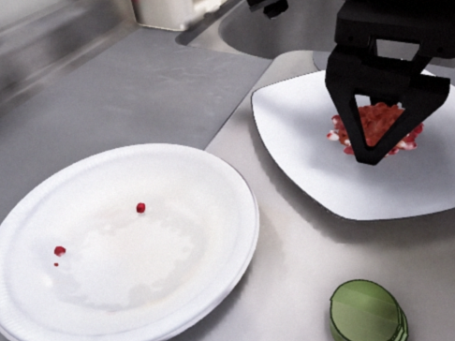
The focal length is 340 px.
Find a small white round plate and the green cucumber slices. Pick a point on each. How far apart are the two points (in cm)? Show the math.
Small white round plate: pixel (51, 313), depth ≈ 17.2 cm
Green cucumber slices: pixel (359, 309), depth ≈ 17.3 cm
Difference across the image ≈ 15.4 cm
Depth difference = 17.3 − 17.2 = 0.1 cm
Total distance = √(difference across the image² + depth difference²) = √(15.4² + 0.1²) = 15.4 cm
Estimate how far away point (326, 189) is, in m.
0.232
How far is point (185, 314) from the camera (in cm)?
15.9
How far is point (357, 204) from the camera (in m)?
0.222
